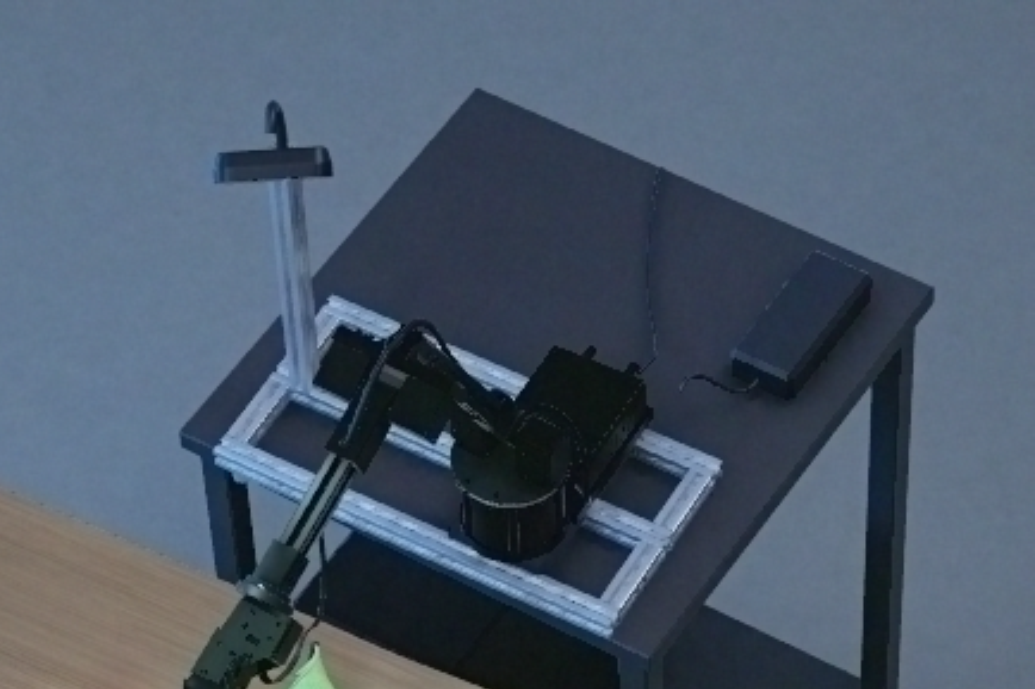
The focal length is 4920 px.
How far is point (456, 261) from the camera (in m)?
4.276
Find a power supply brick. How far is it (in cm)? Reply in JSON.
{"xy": [769, 349], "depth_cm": 415.1}
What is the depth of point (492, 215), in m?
4.307
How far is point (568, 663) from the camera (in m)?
4.552
